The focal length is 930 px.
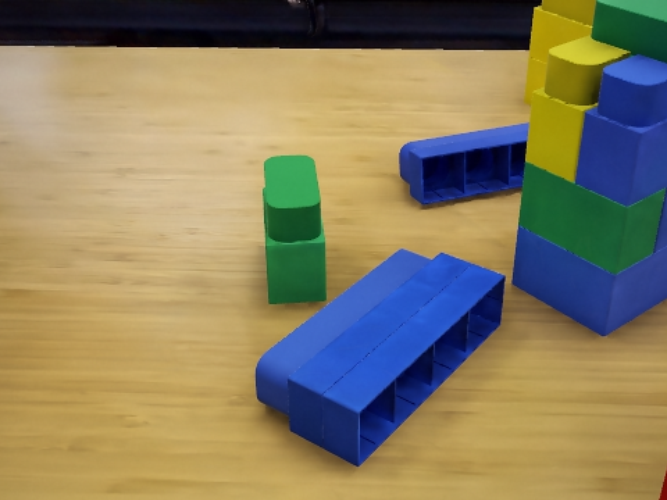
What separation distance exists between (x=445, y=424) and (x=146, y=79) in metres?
0.47

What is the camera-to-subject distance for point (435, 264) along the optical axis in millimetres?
471

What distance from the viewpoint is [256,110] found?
0.72 m

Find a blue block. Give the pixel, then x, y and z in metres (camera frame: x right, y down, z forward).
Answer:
(460, 177), at (0.081, -0.047, 0.592)

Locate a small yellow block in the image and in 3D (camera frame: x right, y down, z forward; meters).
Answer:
[588,59], at (0.119, -0.089, 0.430)

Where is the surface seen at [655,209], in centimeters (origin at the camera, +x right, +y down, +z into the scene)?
(15.6, -2.0, 44.7)

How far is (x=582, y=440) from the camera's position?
40.7 centimetres

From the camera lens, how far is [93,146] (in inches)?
26.21

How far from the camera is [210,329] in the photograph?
47.8 cm

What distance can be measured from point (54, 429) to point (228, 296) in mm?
124

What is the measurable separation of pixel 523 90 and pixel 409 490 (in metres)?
0.45

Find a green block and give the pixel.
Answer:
(553, 200)

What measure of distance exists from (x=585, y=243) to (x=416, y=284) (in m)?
0.09

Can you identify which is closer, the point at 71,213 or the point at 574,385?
the point at 574,385

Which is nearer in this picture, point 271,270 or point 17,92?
point 271,270

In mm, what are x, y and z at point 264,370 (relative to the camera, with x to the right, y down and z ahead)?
(-30, 53, 409)

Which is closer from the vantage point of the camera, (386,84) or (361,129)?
(361,129)

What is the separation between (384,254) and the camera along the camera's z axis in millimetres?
538

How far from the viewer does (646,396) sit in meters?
0.43

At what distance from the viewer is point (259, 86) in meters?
0.76
